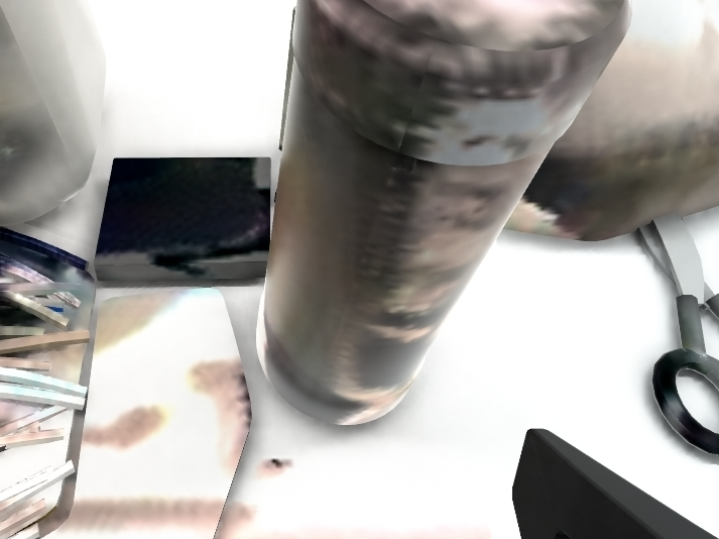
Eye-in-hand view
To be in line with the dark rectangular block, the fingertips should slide 43 millimetres left.
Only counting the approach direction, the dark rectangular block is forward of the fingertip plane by 190 millimetres.
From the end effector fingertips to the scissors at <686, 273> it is 282 millimetres.
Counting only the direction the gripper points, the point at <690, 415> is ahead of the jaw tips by 132 millimetres.
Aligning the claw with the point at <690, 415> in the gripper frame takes 170 millimetres right and 106 millimetres down.
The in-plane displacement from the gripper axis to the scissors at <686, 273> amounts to 194 millimetres right and 75 millimetres down.
